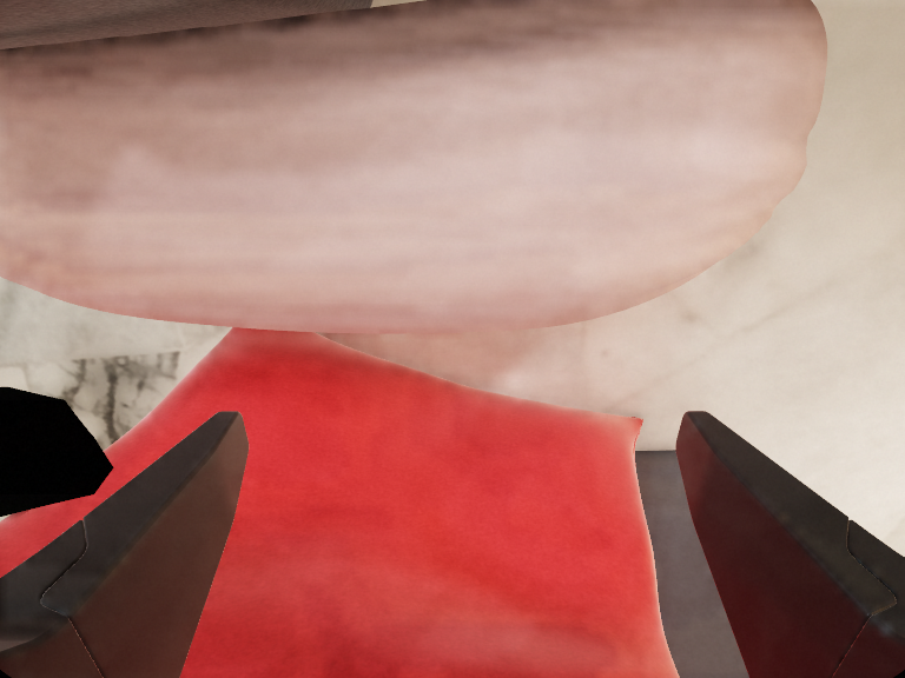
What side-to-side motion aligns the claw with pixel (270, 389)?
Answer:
Roughly 0.136 m left for pixel (270, 389).
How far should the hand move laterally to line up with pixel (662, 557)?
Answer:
Looks like 0.166 m right.
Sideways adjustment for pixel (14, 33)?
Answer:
Probably 0.177 m left.
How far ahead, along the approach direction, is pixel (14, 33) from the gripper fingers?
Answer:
It's 0.181 m.
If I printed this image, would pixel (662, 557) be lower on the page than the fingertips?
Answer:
Yes.
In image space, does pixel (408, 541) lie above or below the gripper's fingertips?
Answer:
In the picture, pixel (408, 541) is below the gripper's fingertips.
